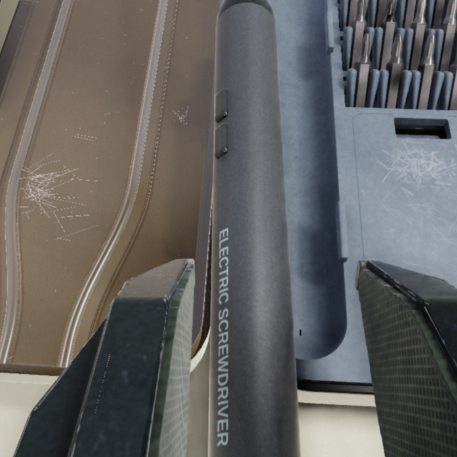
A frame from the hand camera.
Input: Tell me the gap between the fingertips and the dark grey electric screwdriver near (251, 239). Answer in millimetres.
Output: 9
